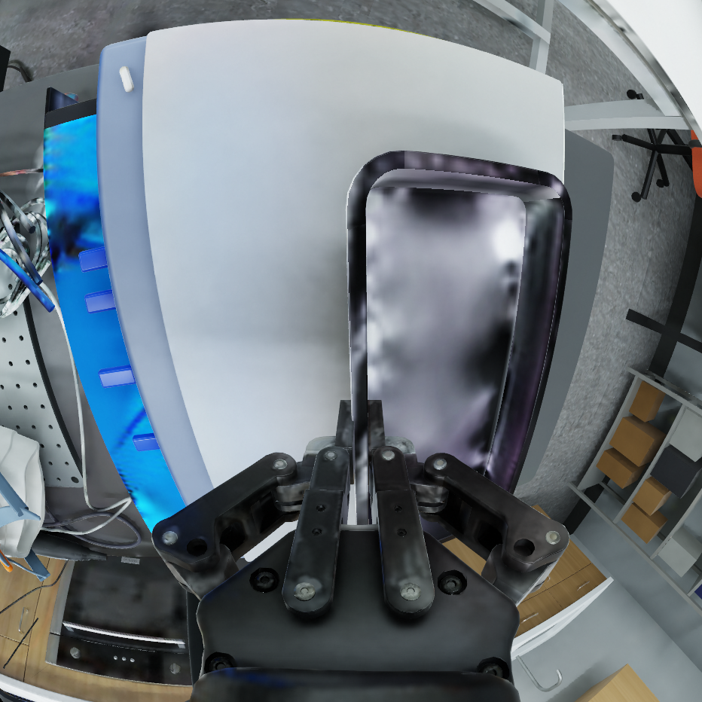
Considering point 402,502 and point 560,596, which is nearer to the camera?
point 402,502

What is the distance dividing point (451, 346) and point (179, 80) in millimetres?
196

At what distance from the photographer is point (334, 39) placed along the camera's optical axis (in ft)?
0.422

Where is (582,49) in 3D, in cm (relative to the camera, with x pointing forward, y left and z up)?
(92.8, -106.8, 140.3)

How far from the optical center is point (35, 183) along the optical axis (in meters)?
0.195

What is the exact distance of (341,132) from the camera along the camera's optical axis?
0.502 ft

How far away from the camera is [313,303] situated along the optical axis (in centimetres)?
18.7

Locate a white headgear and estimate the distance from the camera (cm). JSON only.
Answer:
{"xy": [7, 514], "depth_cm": 16.6}

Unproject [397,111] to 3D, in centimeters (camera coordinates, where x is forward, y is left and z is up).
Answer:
(15.5, -2.4, 12.7)

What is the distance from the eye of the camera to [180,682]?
2.143 ft

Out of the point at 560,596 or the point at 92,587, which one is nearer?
the point at 92,587

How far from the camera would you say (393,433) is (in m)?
0.192

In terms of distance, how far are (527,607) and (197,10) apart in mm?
2600

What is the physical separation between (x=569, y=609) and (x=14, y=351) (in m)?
2.053

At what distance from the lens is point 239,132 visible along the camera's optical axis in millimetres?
139

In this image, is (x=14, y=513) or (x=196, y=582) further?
(x=14, y=513)

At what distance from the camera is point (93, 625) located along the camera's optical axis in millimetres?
702

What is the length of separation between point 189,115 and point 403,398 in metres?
0.182
